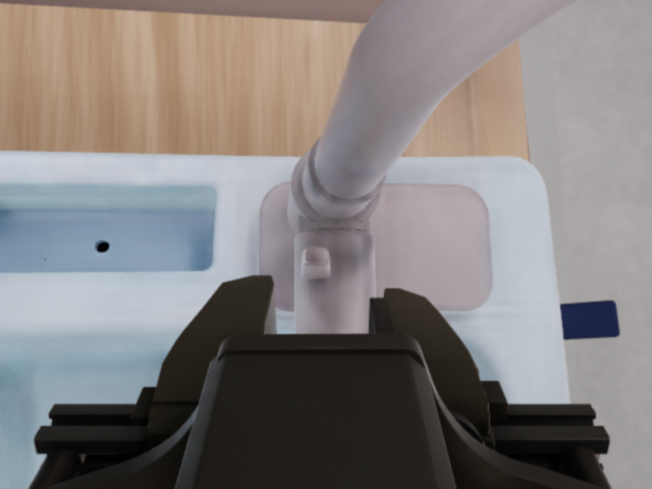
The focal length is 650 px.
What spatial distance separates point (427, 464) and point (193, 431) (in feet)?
0.087

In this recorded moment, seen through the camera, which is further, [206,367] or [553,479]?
[206,367]

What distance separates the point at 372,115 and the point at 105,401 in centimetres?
20.8

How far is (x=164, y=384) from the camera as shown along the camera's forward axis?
11.2 cm

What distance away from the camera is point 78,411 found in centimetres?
11.8

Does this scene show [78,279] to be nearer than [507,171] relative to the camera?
Yes

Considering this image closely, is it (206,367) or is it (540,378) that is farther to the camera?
(540,378)

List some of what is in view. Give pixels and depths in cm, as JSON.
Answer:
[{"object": "blue clamp", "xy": [605, 313], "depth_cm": 29.4}, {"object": "gray toy faucet spout", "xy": [425, 67], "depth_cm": 10.4}]

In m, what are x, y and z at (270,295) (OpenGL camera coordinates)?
(-0.012, -0.011, -0.142)

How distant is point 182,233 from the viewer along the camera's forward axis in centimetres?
27.5

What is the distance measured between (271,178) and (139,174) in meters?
0.049

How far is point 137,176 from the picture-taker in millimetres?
240

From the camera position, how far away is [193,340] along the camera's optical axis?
12.3 cm

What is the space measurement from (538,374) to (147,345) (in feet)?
0.500

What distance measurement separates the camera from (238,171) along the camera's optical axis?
0.245m

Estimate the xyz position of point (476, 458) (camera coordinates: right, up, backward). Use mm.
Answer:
(21, -30, -91)

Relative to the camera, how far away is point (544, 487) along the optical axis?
93mm

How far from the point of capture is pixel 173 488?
0.305 feet
